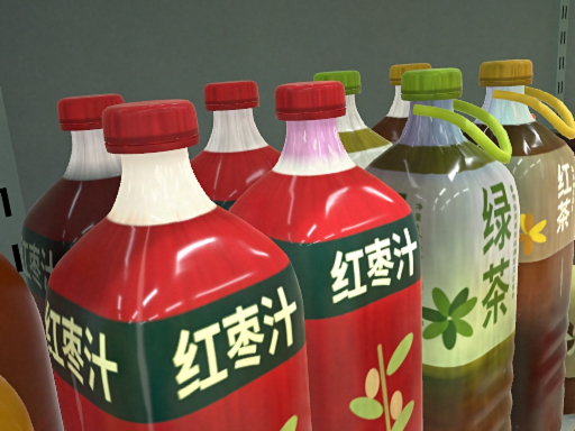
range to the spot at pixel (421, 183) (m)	0.317
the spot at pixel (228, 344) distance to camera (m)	0.202
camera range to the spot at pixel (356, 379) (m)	0.274
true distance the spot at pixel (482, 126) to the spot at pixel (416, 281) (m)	0.163
